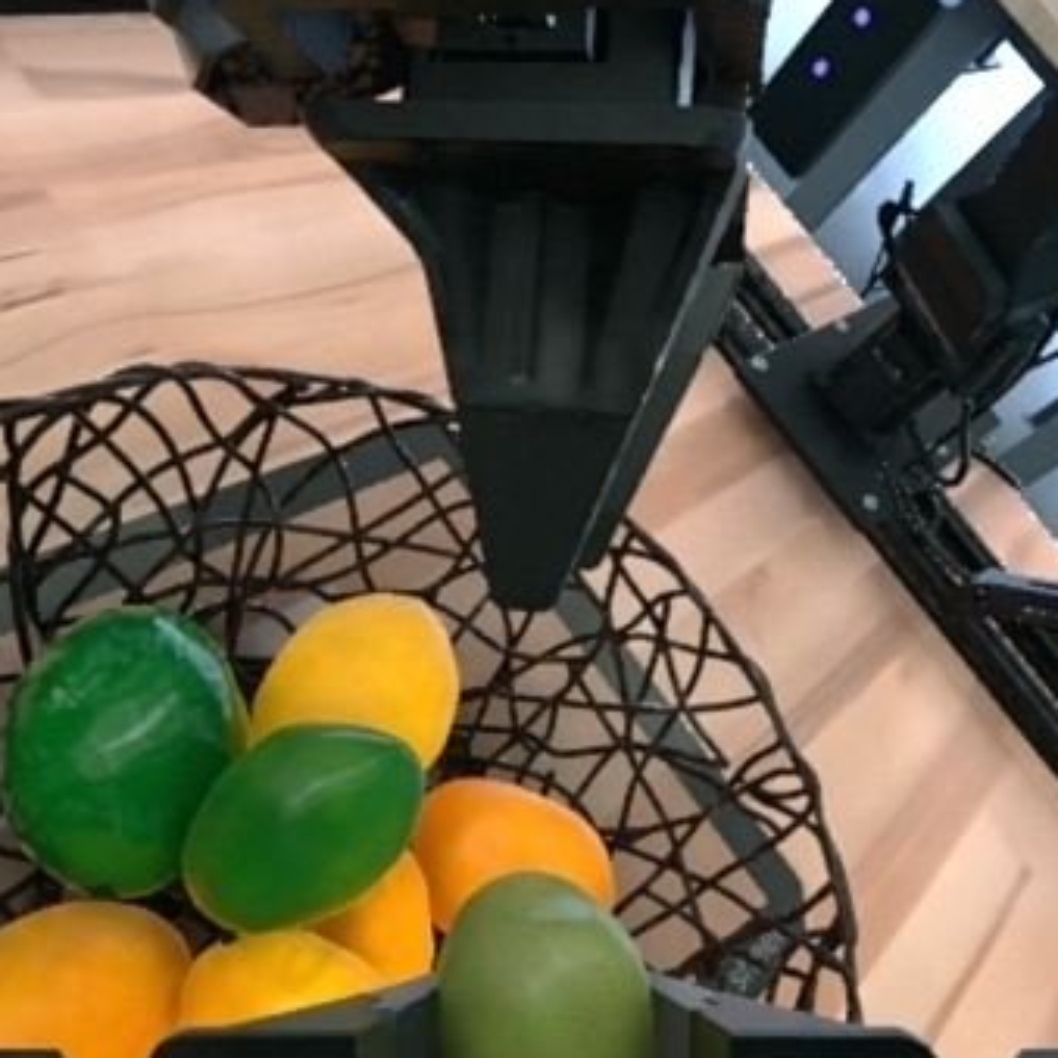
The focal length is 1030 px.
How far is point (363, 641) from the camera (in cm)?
33.2
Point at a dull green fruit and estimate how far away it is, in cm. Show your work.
Location: (510, 987)
Edges: (437, 1023), (651, 1023)
Apparent span = 651 - 437 = 214 px
Actual span ≈ 3.7 cm
Depth = focal length * actual span / apparent span = 1030 * 3.7 / 214 = 17.8 cm
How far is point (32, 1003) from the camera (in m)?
0.247
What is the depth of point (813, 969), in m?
0.325
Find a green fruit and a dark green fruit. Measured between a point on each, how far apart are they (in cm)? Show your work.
Green fruit: pixel (151, 744), depth ≈ 28.0 cm
Dark green fruit: pixel (323, 813), depth ≈ 26.1 cm
Difference across the image ≈ 5.3 cm
Depth difference = 28.0 - 26.1 = 1.9 cm
Straight-line distance = sqrt(difference across the image^2 + depth difference^2) = sqrt(5.3^2 + 1.9^2) = 5.6 cm
